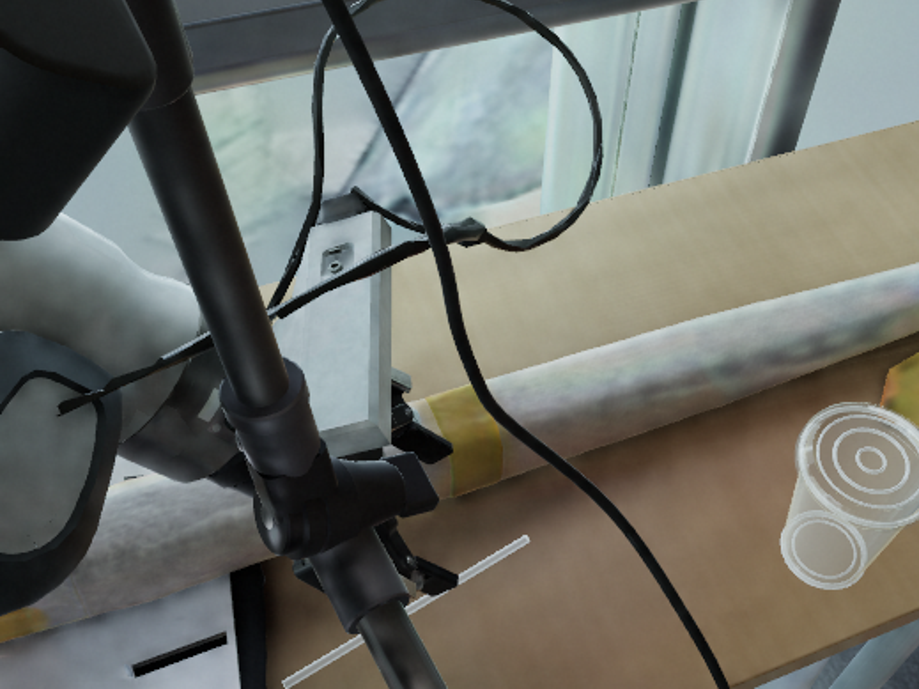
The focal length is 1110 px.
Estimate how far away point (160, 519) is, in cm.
71.4
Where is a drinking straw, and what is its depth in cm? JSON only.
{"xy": [333, 654], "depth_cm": 73.5}
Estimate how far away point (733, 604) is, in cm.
78.7
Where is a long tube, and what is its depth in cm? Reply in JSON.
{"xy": [657, 385], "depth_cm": 84.7}
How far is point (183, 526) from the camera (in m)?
0.715
